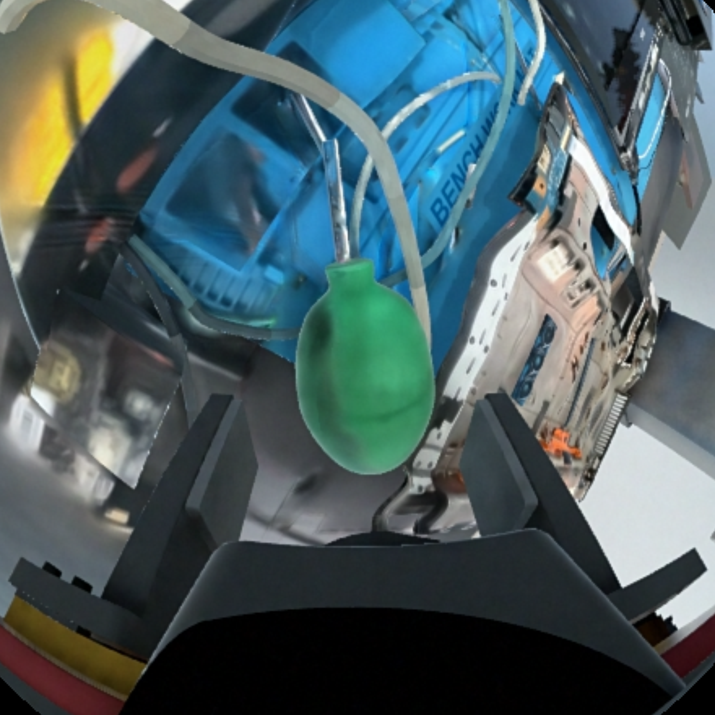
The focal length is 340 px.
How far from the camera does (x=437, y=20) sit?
0.336 feet

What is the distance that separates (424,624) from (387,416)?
0.093 m

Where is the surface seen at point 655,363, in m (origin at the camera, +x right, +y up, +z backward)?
(0.384, -0.014, -0.314)

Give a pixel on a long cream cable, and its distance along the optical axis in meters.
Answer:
[262, 67], 0.045 meters

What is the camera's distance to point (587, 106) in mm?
156

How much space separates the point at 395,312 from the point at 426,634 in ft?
0.322

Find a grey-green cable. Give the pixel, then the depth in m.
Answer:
(441, 238), 0.147 m

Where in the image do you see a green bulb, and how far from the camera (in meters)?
(369, 405), 0.110 meters

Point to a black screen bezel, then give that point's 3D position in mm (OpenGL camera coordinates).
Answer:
(626, 78), at (218, 216, -137)

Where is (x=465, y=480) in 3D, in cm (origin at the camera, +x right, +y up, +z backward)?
(3.2, -3.7, -9.3)

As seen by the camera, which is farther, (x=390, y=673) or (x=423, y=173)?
(x=423, y=173)

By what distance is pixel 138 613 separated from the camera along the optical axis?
33mm

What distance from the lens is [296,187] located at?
0.121 m

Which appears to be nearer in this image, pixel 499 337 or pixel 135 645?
pixel 135 645

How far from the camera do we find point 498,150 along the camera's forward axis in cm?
14.7

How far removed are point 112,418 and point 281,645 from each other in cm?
11.5

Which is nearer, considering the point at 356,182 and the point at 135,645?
the point at 135,645

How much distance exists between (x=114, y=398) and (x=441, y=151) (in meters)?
0.175

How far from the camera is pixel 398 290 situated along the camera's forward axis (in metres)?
0.159

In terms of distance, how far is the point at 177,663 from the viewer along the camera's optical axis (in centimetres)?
1.1

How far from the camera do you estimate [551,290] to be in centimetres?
17.5
